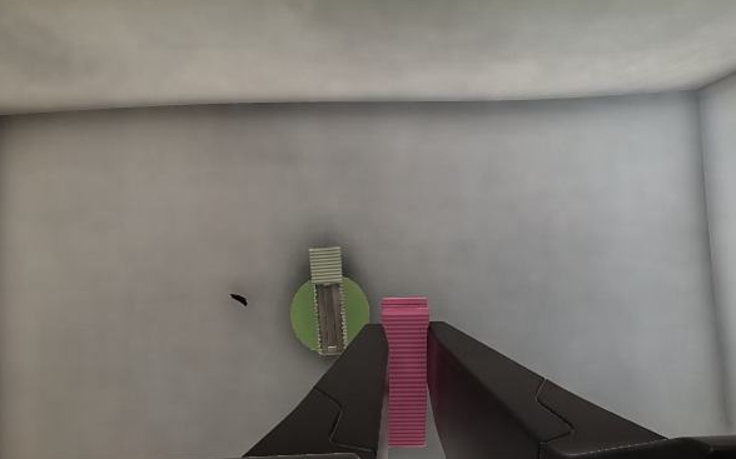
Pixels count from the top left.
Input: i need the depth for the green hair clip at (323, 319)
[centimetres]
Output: about 15.1cm
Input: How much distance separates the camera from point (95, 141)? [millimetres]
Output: about 163mm
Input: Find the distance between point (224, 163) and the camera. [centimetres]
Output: about 16.3cm
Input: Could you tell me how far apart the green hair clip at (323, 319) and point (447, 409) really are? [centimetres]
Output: about 7.0cm
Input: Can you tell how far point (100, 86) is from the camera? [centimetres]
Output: about 13.9cm
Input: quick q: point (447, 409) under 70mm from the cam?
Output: nope
